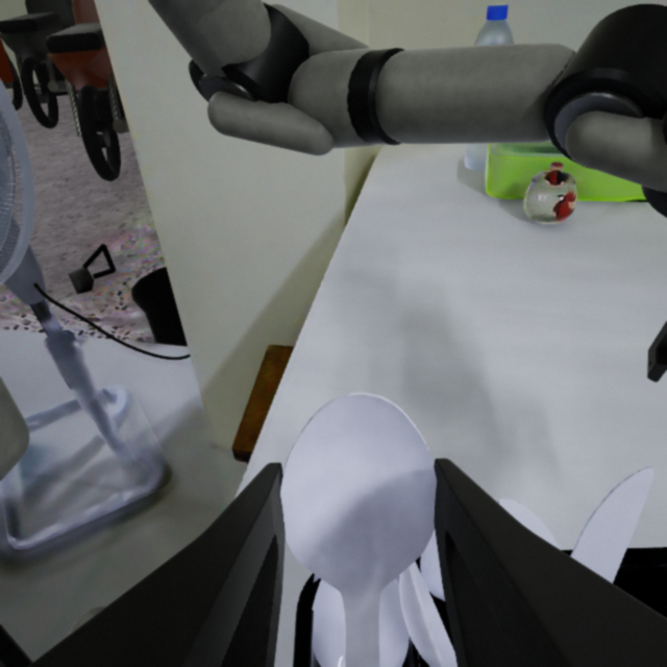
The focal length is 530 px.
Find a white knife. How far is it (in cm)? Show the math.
Position in the image: (617, 522)
Edges: (595, 509), (635, 526)
Apparent span = sqrt((635 - 595)**2 + (526 - 509)**2) = 43 px
Real span ~ 1.6 cm
Depth = focal length * real span / apparent span = 530 * 1.6 / 43 = 19.7 cm
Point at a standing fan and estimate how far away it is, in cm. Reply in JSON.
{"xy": [97, 472], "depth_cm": 132.0}
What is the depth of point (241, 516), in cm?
8.6
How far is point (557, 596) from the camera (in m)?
0.061
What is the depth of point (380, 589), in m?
0.122
